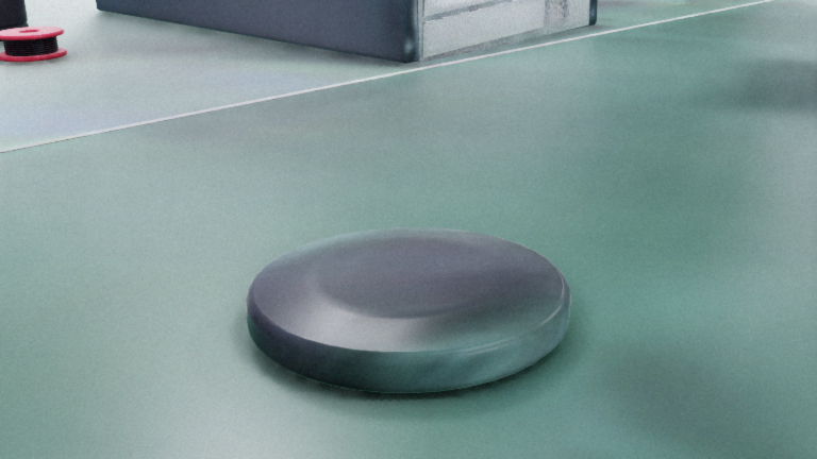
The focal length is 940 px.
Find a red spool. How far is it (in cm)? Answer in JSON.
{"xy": [23, 46], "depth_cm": 52.4}
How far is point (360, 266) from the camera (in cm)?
20.9
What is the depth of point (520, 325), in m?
0.184
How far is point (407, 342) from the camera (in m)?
0.177
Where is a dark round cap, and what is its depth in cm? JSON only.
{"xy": [342, 291], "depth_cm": 19.7}
